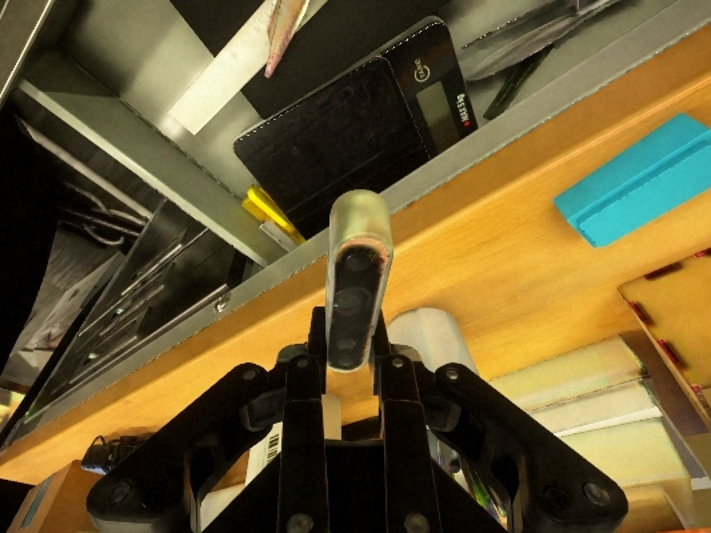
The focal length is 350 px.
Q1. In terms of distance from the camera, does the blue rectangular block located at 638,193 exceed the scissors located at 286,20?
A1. No

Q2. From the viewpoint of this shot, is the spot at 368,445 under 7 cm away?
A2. No

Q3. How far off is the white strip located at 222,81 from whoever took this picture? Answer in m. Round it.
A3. 0.27

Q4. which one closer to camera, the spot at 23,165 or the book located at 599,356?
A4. book located at 599,356

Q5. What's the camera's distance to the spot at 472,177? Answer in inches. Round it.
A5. 9

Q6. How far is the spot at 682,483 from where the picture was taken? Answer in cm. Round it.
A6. 27

